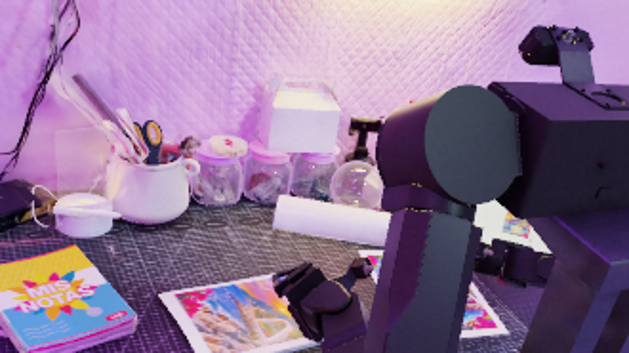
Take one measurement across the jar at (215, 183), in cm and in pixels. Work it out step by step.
Real span ~ 8.6 cm
Endpoints: (213, 206), (218, 166)
Apparent span = sqrt((218 - 213)**2 + (206 - 166)**2) = 40 px
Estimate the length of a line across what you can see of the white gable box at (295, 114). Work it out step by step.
Real span ~ 16.6 cm
Endpoints: (261, 114), (339, 114)
Apparent span = 339 - 261 = 78 px
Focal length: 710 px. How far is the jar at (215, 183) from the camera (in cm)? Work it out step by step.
Depth = focal length * real span / apparent span = 710 * 8.6 / 40 = 152.7 cm
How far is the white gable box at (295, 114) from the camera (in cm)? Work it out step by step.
Depth = focal length * real span / apparent span = 710 * 16.6 / 78 = 151.1 cm
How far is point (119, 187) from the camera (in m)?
1.33
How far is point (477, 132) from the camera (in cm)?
71.4
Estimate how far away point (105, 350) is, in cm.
107.9
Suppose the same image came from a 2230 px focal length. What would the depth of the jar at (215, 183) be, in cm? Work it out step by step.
Depth = focal length * real span / apparent span = 2230 * 8.6 / 40 = 479.4 cm
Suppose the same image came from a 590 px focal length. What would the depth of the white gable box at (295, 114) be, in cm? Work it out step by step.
Depth = focal length * real span / apparent span = 590 * 16.6 / 78 = 125.6 cm
